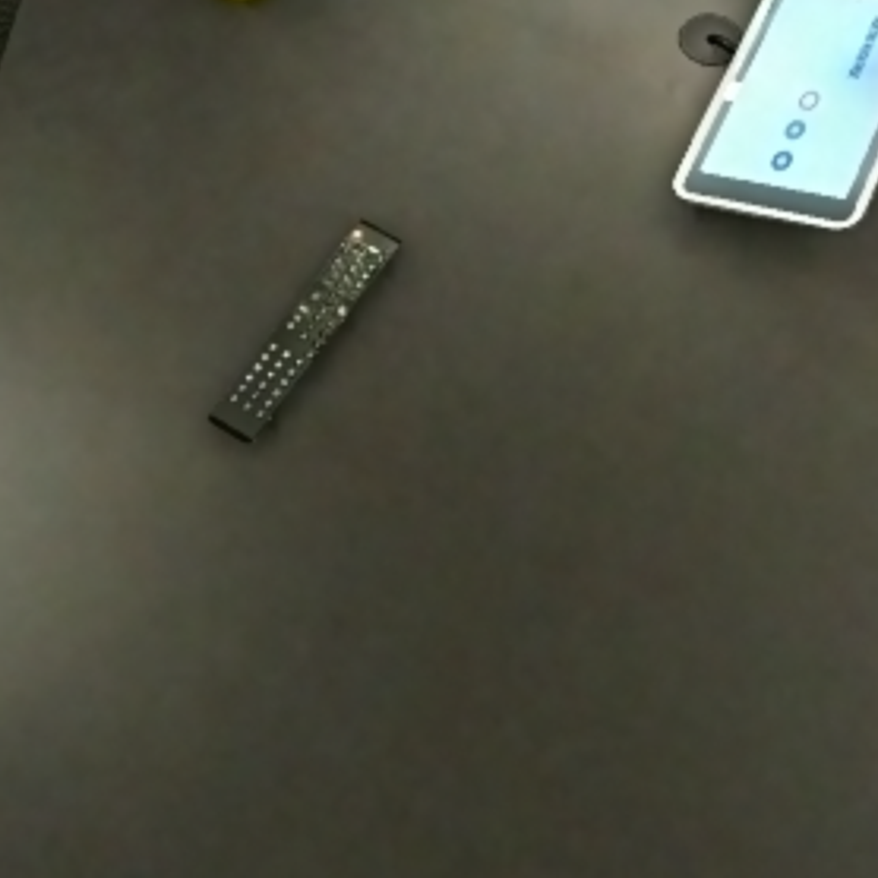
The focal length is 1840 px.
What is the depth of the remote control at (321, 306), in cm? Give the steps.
True span ≈ 21.0 cm
Endpoints: (227, 432), (381, 227)
Span in pixels = √((381 - 227)² + (432 - 227)²) = 256 px
Distance from the camera = focal length · true span / span in pixels = 1840 · 21.0 / 256 = 150.9 cm
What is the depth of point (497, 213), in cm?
150.9
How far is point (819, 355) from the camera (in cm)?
144.0
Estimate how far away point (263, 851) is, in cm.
125.8
